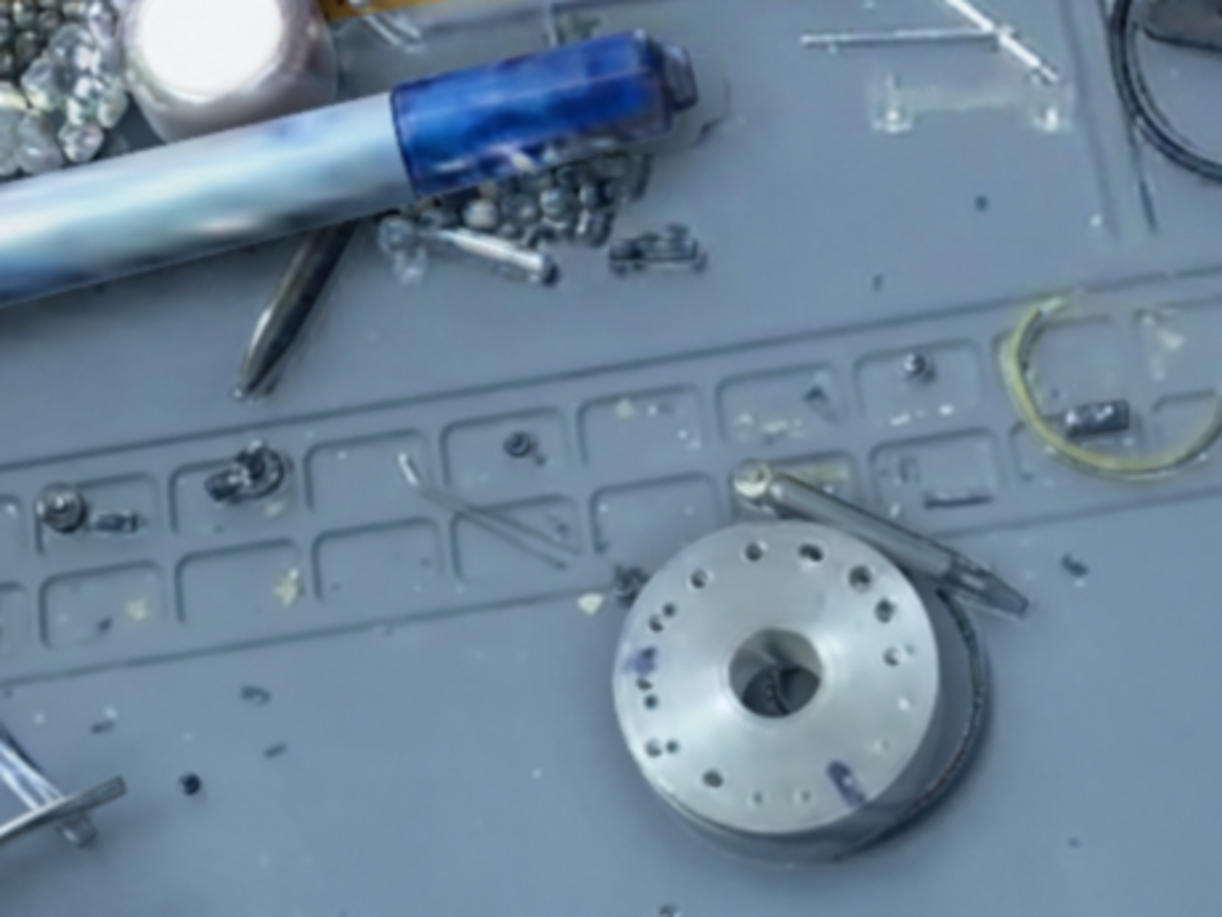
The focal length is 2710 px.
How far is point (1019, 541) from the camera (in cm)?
28.3
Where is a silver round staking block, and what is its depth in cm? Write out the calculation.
Pixel: (727, 629)
Endpoints: (705, 535), (858, 840)
Size in the image = √((858 - 705)² + (840 - 535)²) = 341 px
Actual size ≈ 3.4 cm
Distance = focal length × actual size / size in the image = 2710 × 3.4 / 341 = 27.0 cm
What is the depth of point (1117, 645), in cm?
27.8
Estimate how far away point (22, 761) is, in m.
0.285
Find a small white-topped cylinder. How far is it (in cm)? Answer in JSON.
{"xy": [229, 1], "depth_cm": 29.5}
